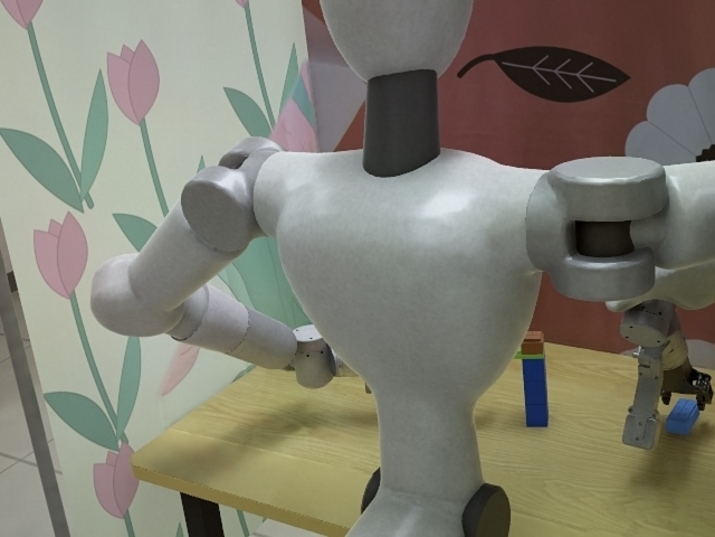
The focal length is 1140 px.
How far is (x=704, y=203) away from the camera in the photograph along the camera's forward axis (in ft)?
3.517

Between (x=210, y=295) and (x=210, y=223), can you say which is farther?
(x=210, y=295)

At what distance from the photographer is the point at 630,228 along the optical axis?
1.077 metres

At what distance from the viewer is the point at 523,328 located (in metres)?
1.204

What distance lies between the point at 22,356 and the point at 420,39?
2.605ft

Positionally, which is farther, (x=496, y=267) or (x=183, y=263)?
(x=183, y=263)

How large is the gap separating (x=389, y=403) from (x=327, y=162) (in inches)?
10.72

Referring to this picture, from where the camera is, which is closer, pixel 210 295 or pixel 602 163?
pixel 602 163

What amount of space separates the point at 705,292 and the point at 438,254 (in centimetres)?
41.8

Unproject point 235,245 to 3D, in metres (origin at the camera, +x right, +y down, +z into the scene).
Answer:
(-0.140, -0.026, 1.305)

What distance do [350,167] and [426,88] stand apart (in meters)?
0.117

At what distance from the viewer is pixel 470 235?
1106 mm

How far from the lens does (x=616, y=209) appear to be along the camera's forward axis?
104.4 centimetres

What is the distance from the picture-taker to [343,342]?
4.040 feet

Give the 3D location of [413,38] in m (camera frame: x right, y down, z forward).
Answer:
(0.055, -0.224, 1.118)

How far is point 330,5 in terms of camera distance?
1.126 meters

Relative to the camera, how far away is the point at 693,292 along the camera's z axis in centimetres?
136.2
